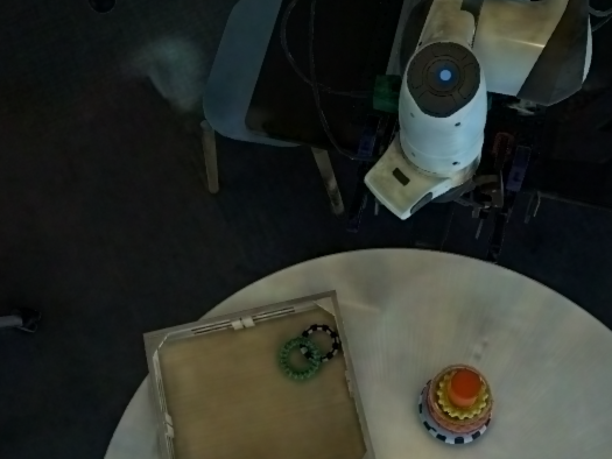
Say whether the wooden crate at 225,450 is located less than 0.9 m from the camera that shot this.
No.

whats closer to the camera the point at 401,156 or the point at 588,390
The point at 401,156.

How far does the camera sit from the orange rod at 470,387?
1.26 m.

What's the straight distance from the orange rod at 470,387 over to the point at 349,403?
0.25 m.

